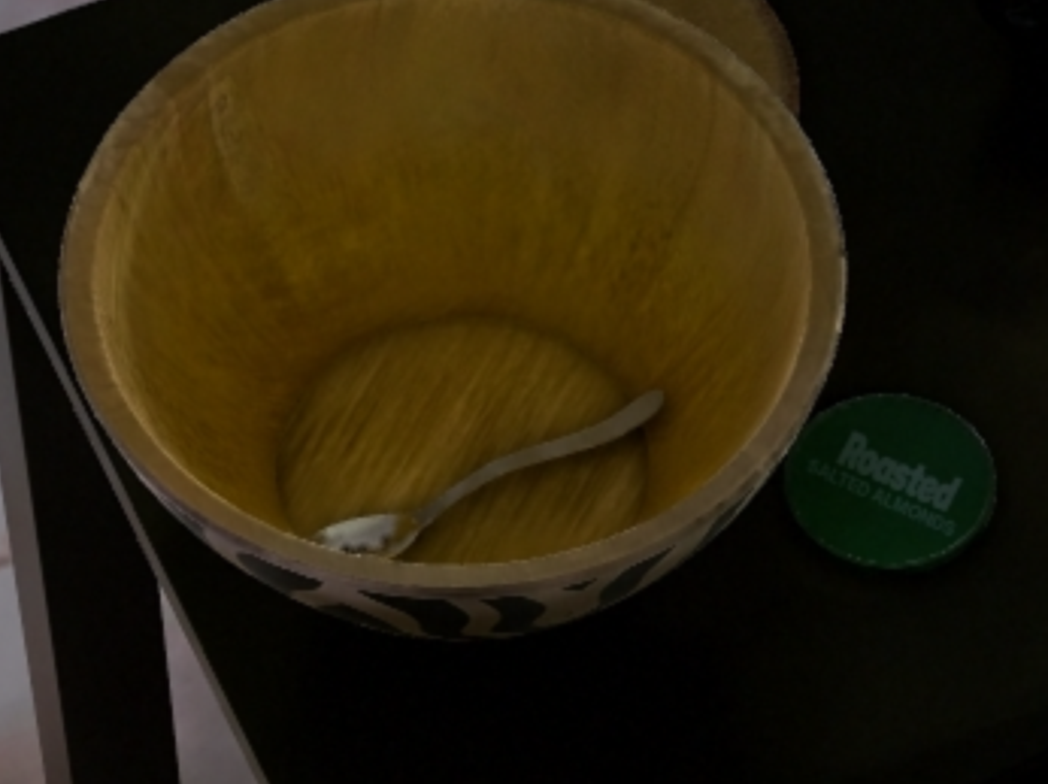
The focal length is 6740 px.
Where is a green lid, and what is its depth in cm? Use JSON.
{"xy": [913, 455], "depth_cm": 279.3}
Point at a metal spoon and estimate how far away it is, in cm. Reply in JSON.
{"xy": [371, 537], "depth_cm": 275.4}
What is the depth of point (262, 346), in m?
2.79
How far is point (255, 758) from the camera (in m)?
2.72
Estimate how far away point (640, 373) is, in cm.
279.6
